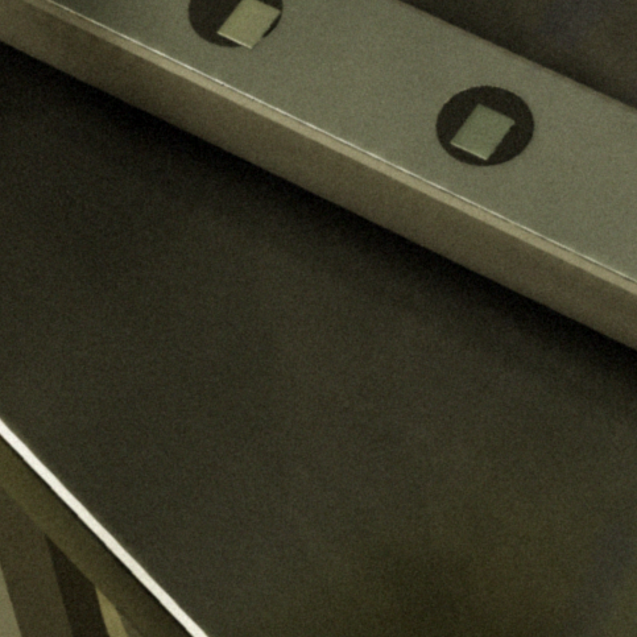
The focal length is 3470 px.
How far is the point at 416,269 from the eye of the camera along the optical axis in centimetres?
56.5

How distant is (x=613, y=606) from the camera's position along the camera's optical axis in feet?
1.740

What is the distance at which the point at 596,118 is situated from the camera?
1.827 feet

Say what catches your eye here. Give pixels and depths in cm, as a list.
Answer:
- long grey bar [575,199]: 54.9 cm

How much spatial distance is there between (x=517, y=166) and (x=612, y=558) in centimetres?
6.5

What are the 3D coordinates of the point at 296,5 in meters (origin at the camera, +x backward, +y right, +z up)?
(-0.573, -0.004, 0.052)

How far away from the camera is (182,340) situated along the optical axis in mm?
561

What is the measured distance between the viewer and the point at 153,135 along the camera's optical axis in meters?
0.583

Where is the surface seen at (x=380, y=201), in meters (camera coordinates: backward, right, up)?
(-0.562, 0.010, 0.019)

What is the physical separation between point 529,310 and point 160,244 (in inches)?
2.45

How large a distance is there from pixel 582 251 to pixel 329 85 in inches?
2.06

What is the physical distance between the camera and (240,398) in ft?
1.820

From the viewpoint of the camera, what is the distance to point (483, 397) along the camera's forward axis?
1.810ft

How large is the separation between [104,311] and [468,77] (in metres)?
0.070

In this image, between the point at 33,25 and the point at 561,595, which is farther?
the point at 33,25

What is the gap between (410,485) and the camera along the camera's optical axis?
544 mm

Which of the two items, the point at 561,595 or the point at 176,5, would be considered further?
the point at 176,5
